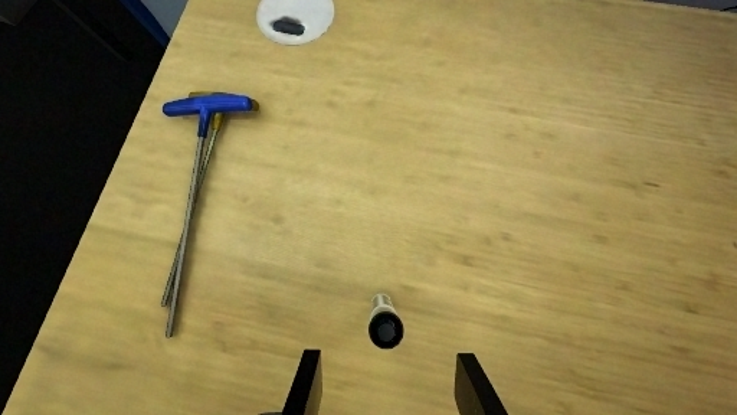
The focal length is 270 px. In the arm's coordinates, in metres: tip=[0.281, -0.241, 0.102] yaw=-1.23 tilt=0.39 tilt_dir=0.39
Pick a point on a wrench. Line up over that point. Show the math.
Wrench: at (219, 121)
Where the gripper would land: (384, 348)
Gap right in the image ≈ -0.173 m
Gap up in the image ≈ 0.197 m
Image right, in the arm's axes = (cos(yaw), sin(yaw)) = (cos(-1.23), sin(-1.23)) = (0.334, -0.942)
Image up, in the arm's axes = (-sin(yaw), cos(yaw)) = (0.942, 0.334)
Move = gap right * image right + gap up * image up = -0.173 * (0.334, -0.942) + 0.197 * (0.942, 0.334) = (0.128, 0.229) m
Goal = tip + move = (0.281, -0.241) + (0.128, 0.229) = (0.409, -0.012) m
Distance to move = sqrt(0.128^2 + 0.229^2) = 0.262 m
Already lined up (within 0.02 m)? 0.262 >= 0.02, so no
